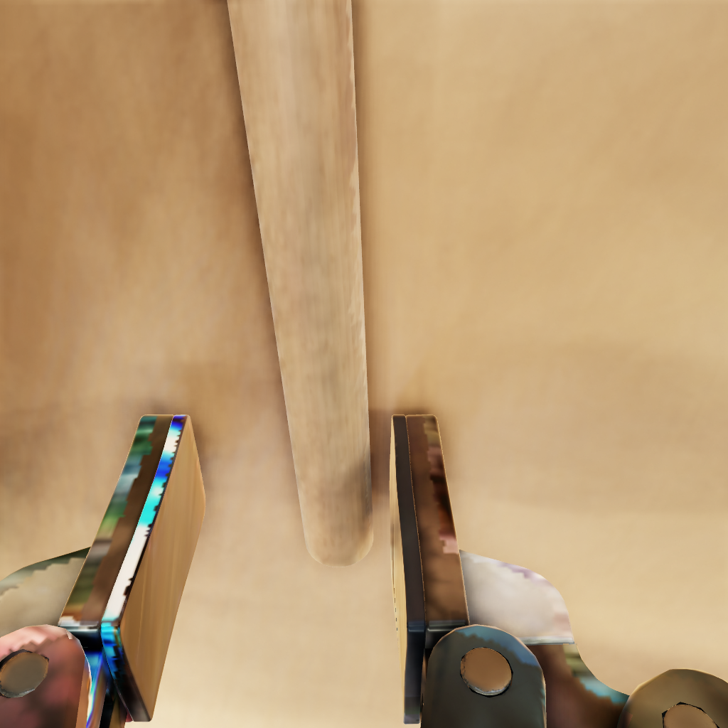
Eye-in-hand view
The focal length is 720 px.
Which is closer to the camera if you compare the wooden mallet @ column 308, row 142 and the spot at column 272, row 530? wooden mallet @ column 308, row 142
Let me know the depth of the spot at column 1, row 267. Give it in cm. 10.4
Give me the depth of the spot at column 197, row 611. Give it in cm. 15.2
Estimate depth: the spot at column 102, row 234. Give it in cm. 9.8
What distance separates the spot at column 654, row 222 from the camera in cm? 8.7
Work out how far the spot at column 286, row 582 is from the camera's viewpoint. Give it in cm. 14.2
